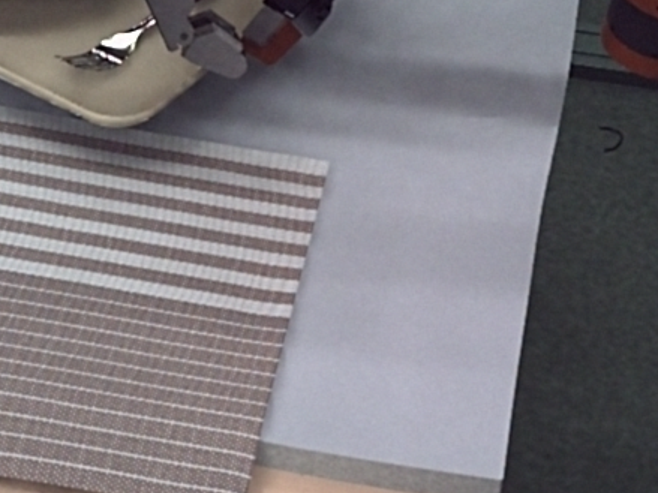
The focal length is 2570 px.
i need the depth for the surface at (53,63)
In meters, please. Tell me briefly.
Around 1.62 m.
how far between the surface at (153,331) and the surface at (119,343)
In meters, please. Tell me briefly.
I get 0.02 m.
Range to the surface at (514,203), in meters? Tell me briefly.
I'd say 1.61 m.
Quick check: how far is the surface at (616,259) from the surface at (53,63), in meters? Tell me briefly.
approx 1.07 m
